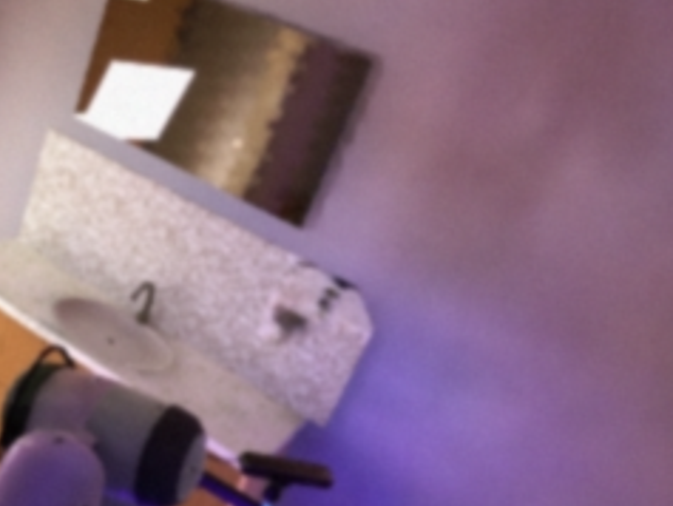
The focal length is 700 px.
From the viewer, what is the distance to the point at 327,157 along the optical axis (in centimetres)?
206.9

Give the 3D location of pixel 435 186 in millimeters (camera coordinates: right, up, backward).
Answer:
(254, 182, -2016)

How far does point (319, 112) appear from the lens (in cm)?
205.9

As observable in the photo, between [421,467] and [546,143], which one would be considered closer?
[546,143]

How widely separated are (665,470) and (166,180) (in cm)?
161.3

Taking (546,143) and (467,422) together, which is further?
(467,422)

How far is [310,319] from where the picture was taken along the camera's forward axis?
2165mm

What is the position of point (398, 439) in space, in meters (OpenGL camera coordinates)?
(0.170, -0.551, -2.146)

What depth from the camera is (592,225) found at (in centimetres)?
191.7

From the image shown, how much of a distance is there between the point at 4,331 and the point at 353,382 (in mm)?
1110

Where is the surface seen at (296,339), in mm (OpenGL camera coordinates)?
(-134, -267, -2188)

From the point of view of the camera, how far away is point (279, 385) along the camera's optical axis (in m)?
2.227

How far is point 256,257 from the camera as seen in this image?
7.189 feet

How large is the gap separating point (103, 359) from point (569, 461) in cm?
131.2

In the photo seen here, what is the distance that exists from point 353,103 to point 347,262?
456mm

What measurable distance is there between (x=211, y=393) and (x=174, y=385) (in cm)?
11.9

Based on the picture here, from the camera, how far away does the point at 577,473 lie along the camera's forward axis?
6.590ft

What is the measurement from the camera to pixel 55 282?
7.550 feet

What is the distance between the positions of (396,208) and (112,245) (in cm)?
98.7

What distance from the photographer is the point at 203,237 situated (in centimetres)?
224.0
